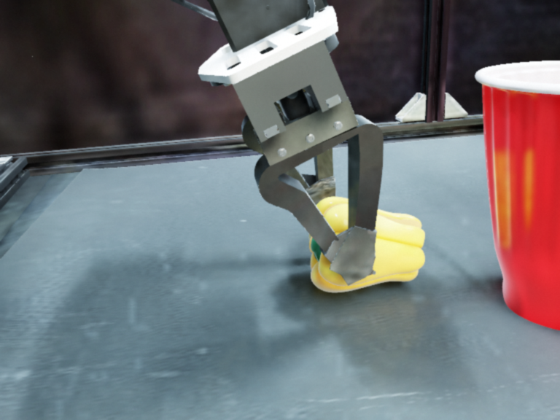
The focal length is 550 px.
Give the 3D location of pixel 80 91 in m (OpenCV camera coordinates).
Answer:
(-0.199, -0.118, 0.553)

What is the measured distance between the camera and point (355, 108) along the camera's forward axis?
60.7 cm

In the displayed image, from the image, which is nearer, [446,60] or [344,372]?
[344,372]

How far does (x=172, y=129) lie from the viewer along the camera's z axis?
584 mm

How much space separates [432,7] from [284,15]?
37.5 centimetres

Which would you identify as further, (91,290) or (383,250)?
(91,290)

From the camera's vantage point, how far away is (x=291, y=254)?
1.132ft

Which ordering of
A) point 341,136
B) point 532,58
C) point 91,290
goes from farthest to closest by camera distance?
point 532,58, point 91,290, point 341,136

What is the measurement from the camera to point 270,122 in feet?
0.64

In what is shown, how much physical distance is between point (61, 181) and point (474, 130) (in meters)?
0.44

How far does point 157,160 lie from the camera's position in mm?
566

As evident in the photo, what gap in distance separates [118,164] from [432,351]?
1.335 ft

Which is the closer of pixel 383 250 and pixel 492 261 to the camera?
pixel 383 250

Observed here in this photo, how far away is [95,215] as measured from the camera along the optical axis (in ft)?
1.41

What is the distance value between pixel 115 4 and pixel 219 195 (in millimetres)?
226

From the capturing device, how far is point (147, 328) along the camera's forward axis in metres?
0.27

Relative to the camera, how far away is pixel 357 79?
59.7 cm

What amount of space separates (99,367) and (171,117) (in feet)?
1.23

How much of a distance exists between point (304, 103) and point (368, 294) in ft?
0.41

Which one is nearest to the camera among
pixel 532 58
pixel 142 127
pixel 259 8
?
pixel 259 8

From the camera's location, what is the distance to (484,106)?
0.826 feet

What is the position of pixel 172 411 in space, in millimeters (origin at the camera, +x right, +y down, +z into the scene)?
(-42, 78, 215)

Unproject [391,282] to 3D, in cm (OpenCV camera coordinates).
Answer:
(6.1, 4.0, 30.4)
